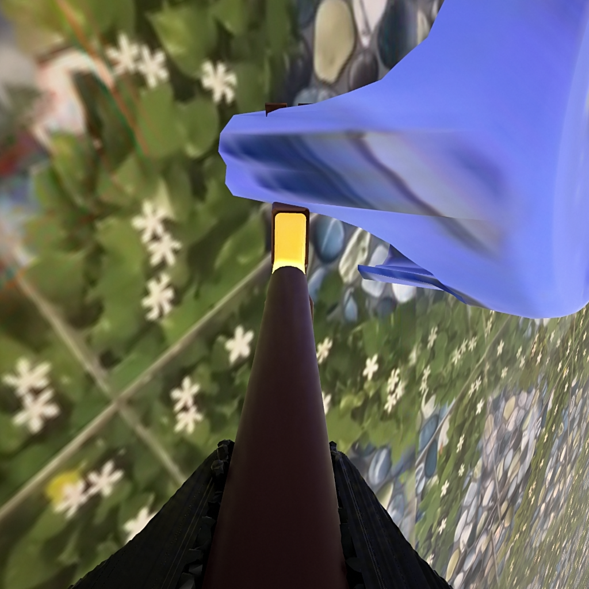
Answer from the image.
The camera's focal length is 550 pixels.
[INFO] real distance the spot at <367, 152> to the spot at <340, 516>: 19.3 cm
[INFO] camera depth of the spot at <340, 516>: 7.0 cm
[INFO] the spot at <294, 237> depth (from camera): 24.2 cm
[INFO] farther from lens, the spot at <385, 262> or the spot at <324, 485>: the spot at <385, 262>
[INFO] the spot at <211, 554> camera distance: 6.2 cm
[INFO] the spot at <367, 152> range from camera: 23.9 cm
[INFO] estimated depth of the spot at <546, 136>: 20.2 cm
